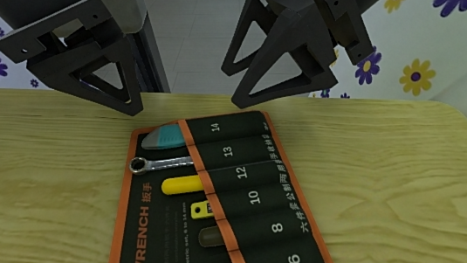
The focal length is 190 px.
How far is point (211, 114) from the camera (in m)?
0.296
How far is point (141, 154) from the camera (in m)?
0.248
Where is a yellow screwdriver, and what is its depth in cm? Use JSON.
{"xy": [170, 183], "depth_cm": 20.4}
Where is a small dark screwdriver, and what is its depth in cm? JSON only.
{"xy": [212, 232], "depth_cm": 17.5}
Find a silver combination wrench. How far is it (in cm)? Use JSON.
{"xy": [165, 164], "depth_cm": 23.3}
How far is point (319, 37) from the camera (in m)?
0.115
